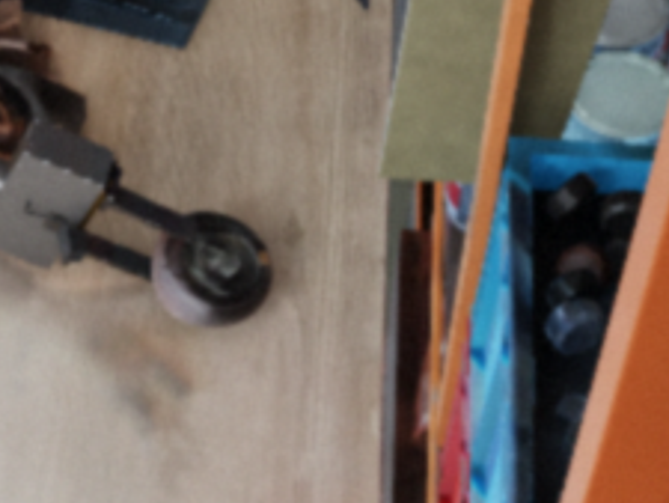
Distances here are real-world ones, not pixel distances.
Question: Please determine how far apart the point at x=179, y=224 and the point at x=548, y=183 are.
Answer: around 0.51 m

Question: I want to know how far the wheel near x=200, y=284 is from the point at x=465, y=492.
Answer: around 0.44 m

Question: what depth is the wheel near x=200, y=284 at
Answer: around 2.03 m

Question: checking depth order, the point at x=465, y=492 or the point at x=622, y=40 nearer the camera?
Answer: the point at x=465, y=492

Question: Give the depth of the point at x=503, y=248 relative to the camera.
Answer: around 1.57 m

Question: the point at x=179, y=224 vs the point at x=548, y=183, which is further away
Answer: the point at x=179, y=224

